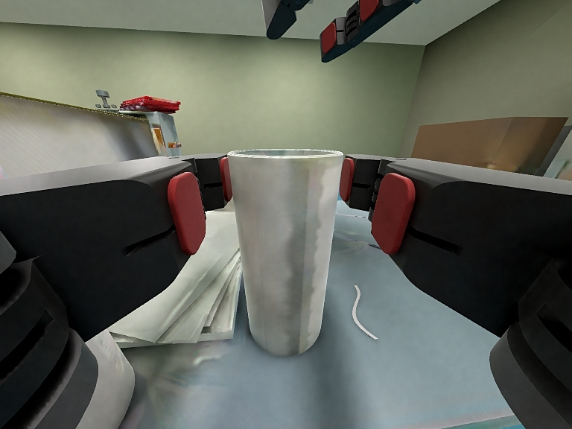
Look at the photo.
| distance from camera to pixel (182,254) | 6.9 cm |
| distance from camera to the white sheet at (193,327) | 15.3 cm |
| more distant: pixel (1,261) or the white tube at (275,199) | the white tube at (275,199) |
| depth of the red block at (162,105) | 38.3 cm |
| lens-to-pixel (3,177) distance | 7.9 cm |
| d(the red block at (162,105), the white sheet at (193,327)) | 46.0 cm |
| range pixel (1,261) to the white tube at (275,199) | 8.4 cm |
